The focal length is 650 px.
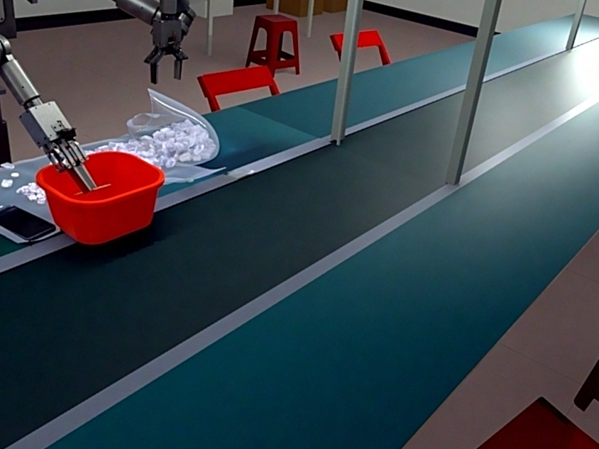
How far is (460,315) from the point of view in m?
1.38

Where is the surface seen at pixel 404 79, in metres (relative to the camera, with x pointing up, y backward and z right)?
(0.659, -2.940, 0.480)

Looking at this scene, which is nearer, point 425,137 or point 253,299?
point 253,299

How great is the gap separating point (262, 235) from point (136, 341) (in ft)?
1.57

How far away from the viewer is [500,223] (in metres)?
1.78

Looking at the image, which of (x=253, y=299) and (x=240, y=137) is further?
(x=240, y=137)

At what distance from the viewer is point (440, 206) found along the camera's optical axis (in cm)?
183.1

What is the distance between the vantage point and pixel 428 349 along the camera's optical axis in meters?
1.27

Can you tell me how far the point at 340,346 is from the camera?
4.122ft

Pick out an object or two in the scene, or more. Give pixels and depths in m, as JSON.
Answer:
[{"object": "red chair", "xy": [226, 85], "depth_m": 2.807}, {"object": "black phone", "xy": [33, 224], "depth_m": 1.509}, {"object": "clear bag", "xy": [177, 135], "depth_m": 1.844}]

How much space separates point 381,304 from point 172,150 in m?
0.80

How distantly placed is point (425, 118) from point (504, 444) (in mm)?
1376

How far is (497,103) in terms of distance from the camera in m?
2.78

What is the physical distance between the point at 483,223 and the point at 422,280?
378 millimetres

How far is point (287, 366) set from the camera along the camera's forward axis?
119.4cm

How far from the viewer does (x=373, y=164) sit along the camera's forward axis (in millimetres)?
2061

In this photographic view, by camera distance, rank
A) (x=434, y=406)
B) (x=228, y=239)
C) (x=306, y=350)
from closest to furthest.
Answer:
(x=434, y=406), (x=306, y=350), (x=228, y=239)

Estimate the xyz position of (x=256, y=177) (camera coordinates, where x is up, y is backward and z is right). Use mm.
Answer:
(136, -1894, -124)
